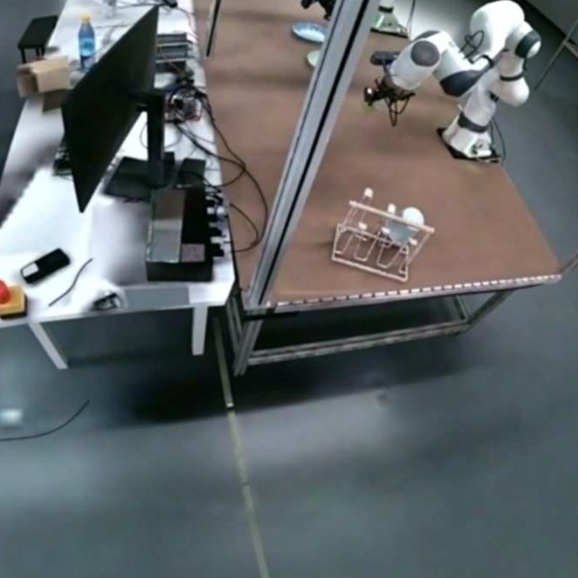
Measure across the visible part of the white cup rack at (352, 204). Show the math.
Actual span ≈ 19.2 cm
Edge pixels: (361, 268), (395, 208)
Apparent span = √((395 − 361)² + (268 − 208)²) = 69 px
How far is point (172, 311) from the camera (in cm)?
179.4
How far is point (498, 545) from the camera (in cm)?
157.1
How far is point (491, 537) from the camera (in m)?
1.586
